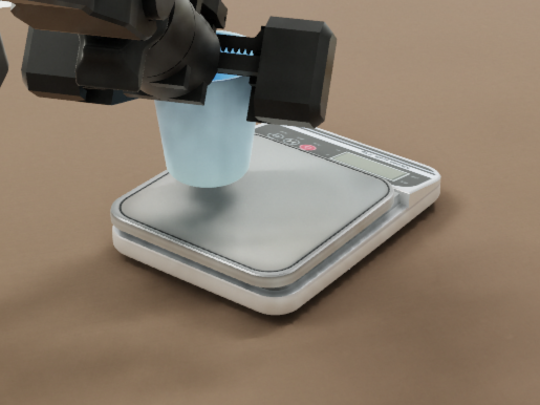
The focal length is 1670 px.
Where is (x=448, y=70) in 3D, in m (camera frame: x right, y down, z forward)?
(0.145, -0.107, 1.355)

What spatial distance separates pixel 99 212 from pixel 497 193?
0.927 ft

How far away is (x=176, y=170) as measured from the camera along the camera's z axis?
3.565 feet

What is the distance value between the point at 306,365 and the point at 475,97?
15.12 inches

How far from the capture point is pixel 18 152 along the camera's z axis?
1.237m

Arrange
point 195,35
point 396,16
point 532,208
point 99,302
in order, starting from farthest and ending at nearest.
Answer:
point 396,16 → point 532,208 → point 99,302 → point 195,35

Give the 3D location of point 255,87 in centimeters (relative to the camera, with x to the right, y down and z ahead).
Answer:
(-0.9, -6.9, 100.8)

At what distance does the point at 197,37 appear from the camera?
94.1 cm

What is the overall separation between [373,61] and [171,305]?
38.5 centimetres

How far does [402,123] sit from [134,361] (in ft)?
1.177

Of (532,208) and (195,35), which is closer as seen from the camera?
(195,35)

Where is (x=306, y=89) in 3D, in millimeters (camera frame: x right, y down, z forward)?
(21, -66, 974)

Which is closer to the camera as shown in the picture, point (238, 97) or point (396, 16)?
point (238, 97)

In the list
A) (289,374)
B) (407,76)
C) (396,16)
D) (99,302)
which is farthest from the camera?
(396,16)

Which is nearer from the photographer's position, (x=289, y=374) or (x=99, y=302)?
(x=289, y=374)

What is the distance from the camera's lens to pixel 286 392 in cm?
98.4

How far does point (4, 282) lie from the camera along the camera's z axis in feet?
3.568

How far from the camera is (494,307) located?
41.72 inches

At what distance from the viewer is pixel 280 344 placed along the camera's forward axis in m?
1.027

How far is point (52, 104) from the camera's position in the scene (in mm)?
1303

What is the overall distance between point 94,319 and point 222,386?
10.9 cm

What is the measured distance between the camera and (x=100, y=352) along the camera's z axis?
3.350 ft

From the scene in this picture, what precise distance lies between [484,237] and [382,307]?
0.113 m
